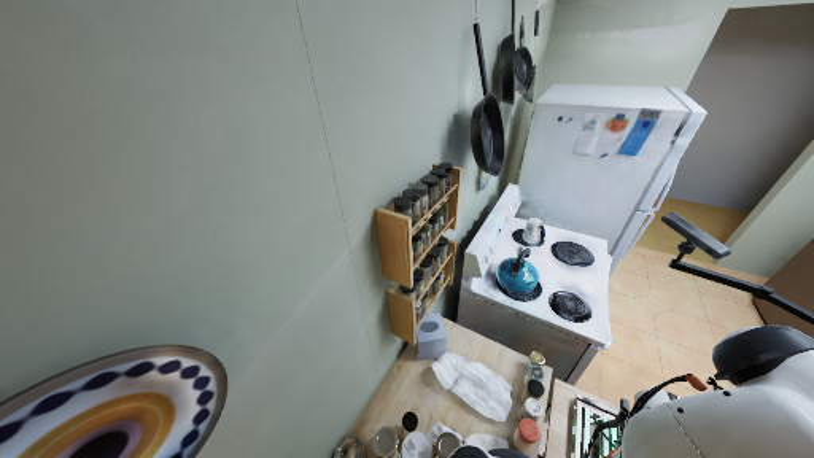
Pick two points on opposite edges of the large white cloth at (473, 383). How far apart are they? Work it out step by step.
Actual span ≈ 15.5 cm
Endpoints: (462, 400), (486, 366)
Span in pixels = sqrt((486 - 462)^2 + (400 - 366)^2) = 42 px
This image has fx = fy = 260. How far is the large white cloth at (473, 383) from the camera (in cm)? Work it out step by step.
Distance = focal length * actual span / span in pixels = 260 * 15.5 / 42 = 96.0 cm
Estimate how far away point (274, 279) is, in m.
0.442
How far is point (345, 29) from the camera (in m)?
0.424
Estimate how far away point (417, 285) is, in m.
0.827
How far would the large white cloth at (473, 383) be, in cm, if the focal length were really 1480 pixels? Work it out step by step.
Distance = focal length * actual span / span in pixels = 1480 * 15.5 / 42 = 546.2 cm
